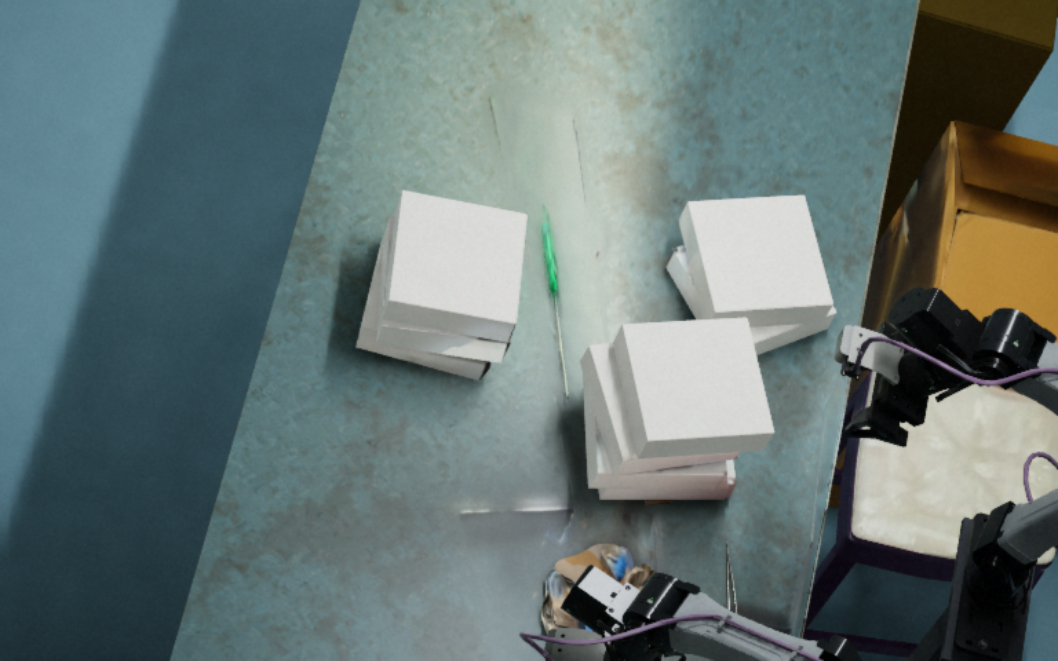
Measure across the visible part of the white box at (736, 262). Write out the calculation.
True span ≈ 17.3 cm
Opposite edges: (690, 266), (820, 257)
Span in the image = sqrt((820 - 690)^2 + (266 - 257)^2) = 130 px
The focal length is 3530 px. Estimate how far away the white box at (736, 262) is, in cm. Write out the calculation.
Depth = focal length * true span / span in the image = 3530 * 17.3 / 130 = 469.8 cm
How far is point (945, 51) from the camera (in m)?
5.181
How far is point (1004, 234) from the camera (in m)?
5.024
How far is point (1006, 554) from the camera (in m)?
4.389
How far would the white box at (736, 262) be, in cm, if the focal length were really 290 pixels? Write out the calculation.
Depth = focal length * true span / span in the image = 290 * 17.3 / 130 = 38.6 cm
